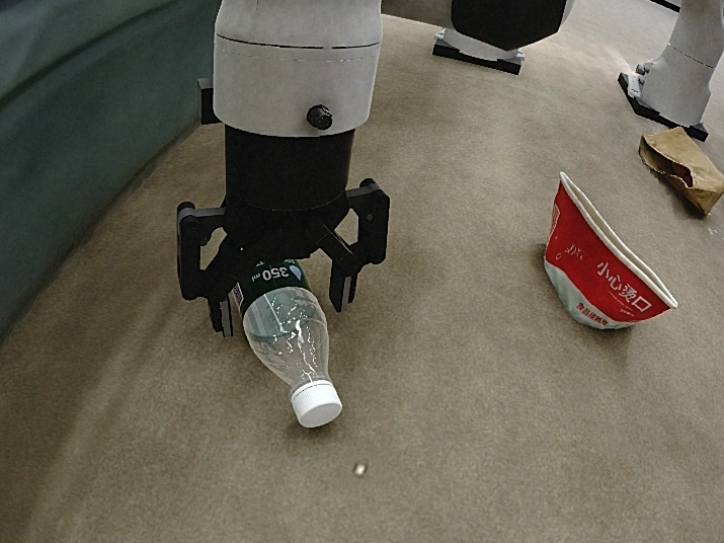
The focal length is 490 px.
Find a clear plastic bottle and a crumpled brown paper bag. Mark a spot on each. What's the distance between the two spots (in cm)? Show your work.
Clear plastic bottle: at (292, 345), depth ≈ 31.6 cm
Crumpled brown paper bag: at (694, 171), depth ≈ 60.7 cm
Difference across the image ≈ 56.2 cm
Depth difference = 60.7 - 31.6 = 29.1 cm
Straight-line distance = √(difference across the image² + depth difference²) = √(56.2² + 29.1²) = 63.3 cm
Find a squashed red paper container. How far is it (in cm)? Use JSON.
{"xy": [622, 296], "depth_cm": 40.3}
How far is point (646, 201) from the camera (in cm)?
61.4
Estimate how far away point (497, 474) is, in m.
0.336
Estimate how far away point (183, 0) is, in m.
0.385
